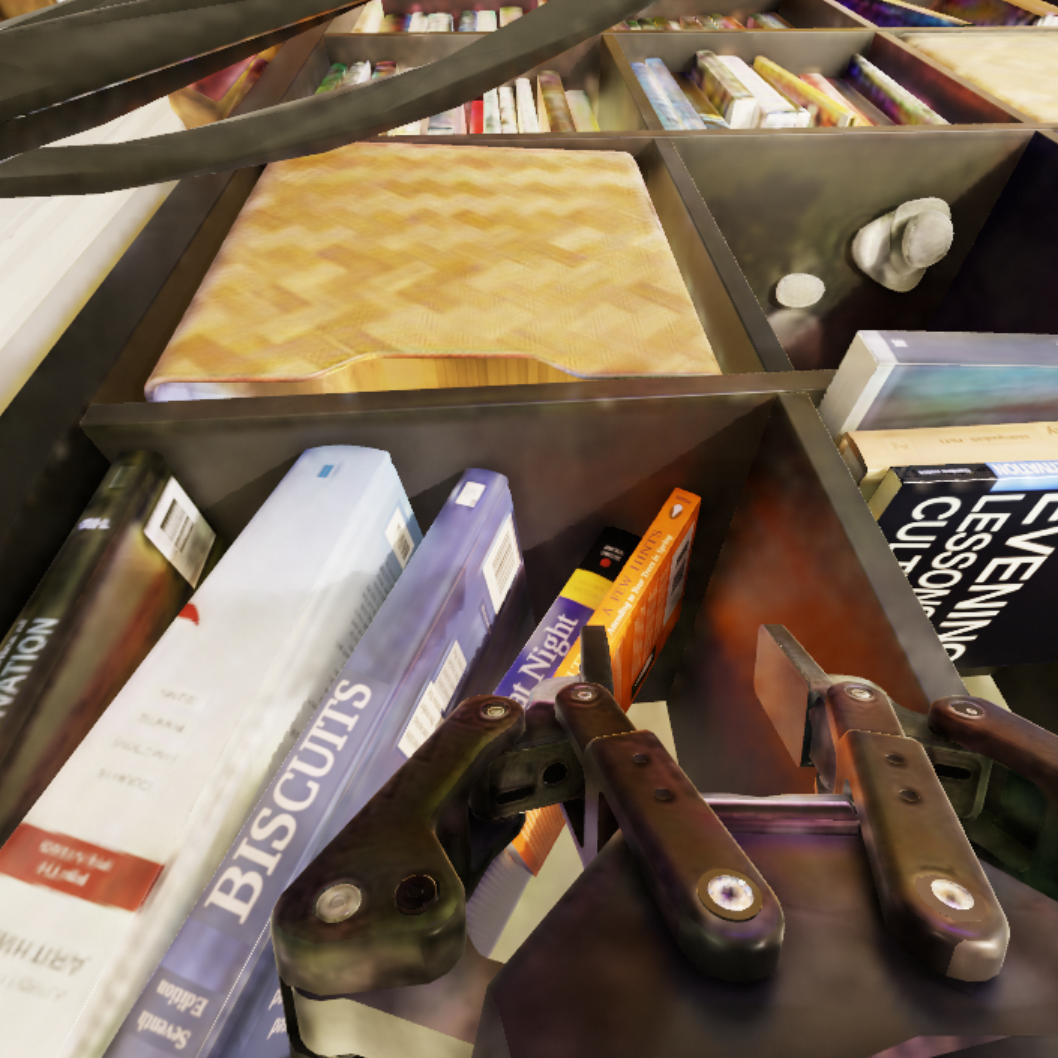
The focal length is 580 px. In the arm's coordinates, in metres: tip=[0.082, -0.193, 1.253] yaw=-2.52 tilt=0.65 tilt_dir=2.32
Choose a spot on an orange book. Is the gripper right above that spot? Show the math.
Orange book: pixel (647, 602)
Spot straight below the gripper: above the image
Gap right in the image ~ 0.019 m
Gap up in the image ~ -0.117 m
Image right, in the arm's axes = (cos(yaw), sin(yaw)) = (cos(-2.52), sin(-2.52)) = (-0.813, -0.582)
Image up, in the arm's axes = (-sin(yaw), cos(yaw)) = (0.582, -0.813)
Move = gap right * image right + gap up * image up = 0.019 * (-0.813, -0.582) + (-0.117) * (0.582, -0.813) = (-0.084, 0.084) m
Target = tip + move = (0.082, -0.193) + (-0.084, 0.084) = (-0.002, -0.109) m
Length of the move = sqrt((-0.084)**2 + 0.084**2) = 0.119 m
Lined up (within 0.02 m)? 0.119 >= 0.02, so no
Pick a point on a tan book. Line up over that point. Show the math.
Tan book: pixel (959, 447)
Spot straight below the gripper: above the image
Gap right in the image ~ 0.162 m
Gap up in the image ~ -0.036 m
Image right, in the arm's axes = (cos(yaw), sin(yaw)) = (cos(-2.52), sin(-2.52)) = (-0.813, -0.582)
Image up, in the arm's axes = (-sin(yaw), cos(yaw)) = (0.582, -0.813)
Move = gap right * image right + gap up * image up = 0.162 * (-0.813, -0.582) + (-0.036) * (0.582, -0.813) = (-0.153, -0.065) m
Target = tip + move = (0.082, -0.193) + (-0.153, -0.065) = (-0.071, -0.258) m
Length of the move = sqrt((-0.153)**2 + (-0.065)**2) = 0.166 m
Lined up to begin with (within 0.02 m)? 0.166 >= 0.02, so no
